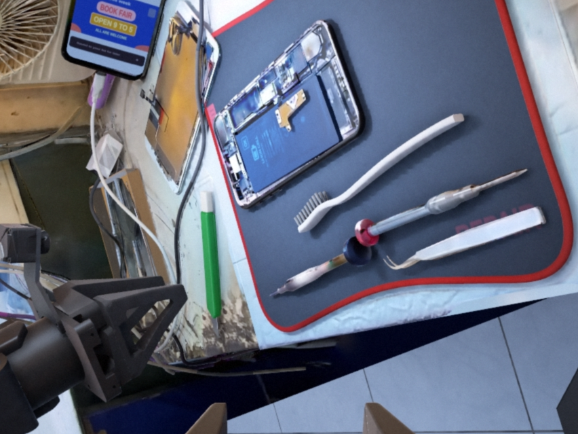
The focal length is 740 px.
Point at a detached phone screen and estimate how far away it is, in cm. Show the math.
Location: (166, 138)
Edge pixels: (168, 31), (170, 188)
Apparent span = sqrt((170 - 168)**2 + (188 - 31)**2) = 157 px
True span ~ 13.8 cm
Distance from the camera = focal length * true span / apparent span = 740 * 13.8 / 157 = 65.0 cm
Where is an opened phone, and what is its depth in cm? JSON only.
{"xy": [327, 111], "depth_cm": 47.1}
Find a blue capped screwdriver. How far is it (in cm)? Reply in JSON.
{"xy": [353, 256], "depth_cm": 46.1}
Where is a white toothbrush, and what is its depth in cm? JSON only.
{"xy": [380, 170], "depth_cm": 43.8}
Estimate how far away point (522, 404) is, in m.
1.30
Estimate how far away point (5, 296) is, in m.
0.87
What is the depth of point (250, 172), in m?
0.55
